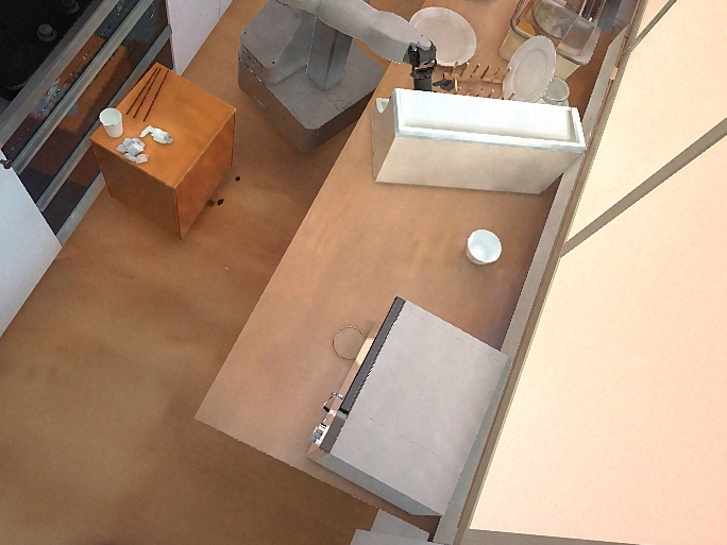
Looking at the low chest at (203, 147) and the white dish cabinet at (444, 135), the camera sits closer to the white dish cabinet.
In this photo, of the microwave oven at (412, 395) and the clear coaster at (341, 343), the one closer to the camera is the microwave oven.
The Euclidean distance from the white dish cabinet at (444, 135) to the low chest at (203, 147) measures 1.0m.
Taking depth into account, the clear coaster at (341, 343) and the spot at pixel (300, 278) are 0.2m apart.
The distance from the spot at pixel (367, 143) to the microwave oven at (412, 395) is 0.9m.
